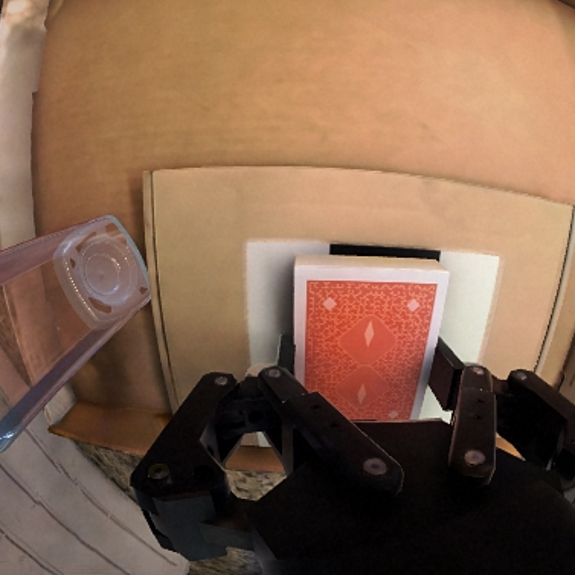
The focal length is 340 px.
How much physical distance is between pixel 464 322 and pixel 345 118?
0.12m

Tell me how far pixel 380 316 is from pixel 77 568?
30.8 centimetres

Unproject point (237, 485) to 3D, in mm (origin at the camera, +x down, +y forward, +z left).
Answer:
(167, 253, 45)

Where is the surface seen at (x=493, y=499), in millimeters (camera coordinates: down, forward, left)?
(49, 58, -47)

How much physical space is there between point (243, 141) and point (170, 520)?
0.16 m

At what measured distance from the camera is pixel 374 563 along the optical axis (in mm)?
35

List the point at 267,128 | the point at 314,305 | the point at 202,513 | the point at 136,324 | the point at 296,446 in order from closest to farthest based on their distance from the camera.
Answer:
1. the point at 202,513
2. the point at 296,446
3. the point at 314,305
4. the point at 267,128
5. the point at 136,324

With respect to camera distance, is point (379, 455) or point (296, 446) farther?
point (296, 446)

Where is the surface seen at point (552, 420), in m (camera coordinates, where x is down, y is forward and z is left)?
(0.044, 0.083, -0.088)

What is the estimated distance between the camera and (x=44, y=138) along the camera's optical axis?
16.6 cm

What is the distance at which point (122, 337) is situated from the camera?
20.8 cm

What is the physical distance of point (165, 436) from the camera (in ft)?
0.27

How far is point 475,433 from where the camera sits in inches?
2.91

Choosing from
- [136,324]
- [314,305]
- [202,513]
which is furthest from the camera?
[136,324]

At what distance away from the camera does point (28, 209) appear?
0.17 m

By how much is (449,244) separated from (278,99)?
0.367 feet

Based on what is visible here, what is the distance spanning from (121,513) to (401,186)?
0.36 m

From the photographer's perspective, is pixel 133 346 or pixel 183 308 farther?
pixel 133 346

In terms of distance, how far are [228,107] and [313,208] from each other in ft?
0.24

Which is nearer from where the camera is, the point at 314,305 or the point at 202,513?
the point at 202,513

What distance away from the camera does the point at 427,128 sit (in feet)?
0.51

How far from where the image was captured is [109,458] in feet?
0.84

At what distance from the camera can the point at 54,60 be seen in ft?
0.49
